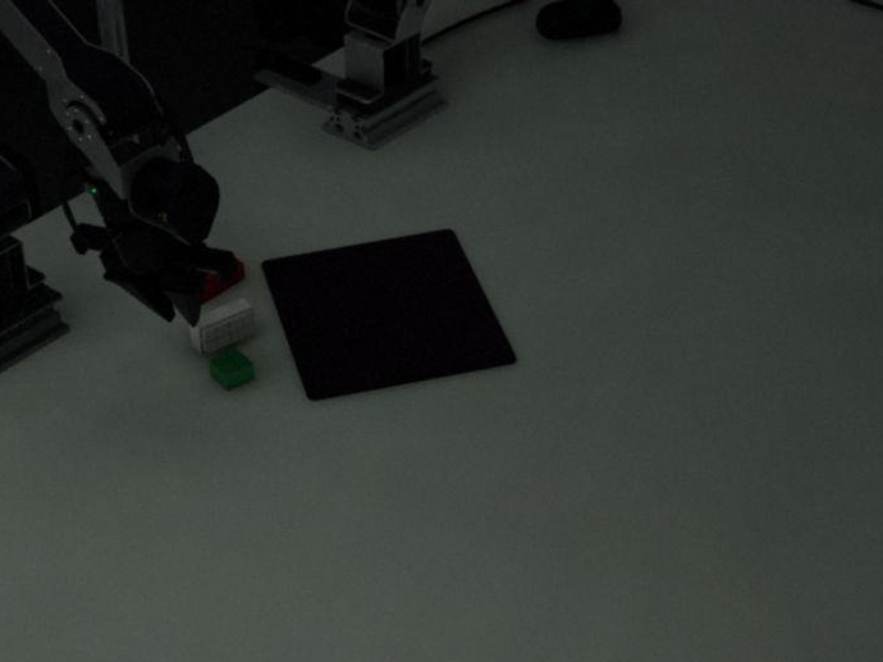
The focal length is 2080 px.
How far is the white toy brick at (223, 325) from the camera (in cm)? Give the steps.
True size ≈ 6.8 cm
Opposite edges: (190, 340), (254, 313)
Size in pixels = √((254 - 190)² + (340 - 313)²) = 69 px
Depth = focal length · true size / size in pixels = 2080 · 6.8 / 69 = 205.0 cm
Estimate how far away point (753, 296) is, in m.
2.10
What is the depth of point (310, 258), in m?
2.18
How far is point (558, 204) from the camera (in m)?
2.25
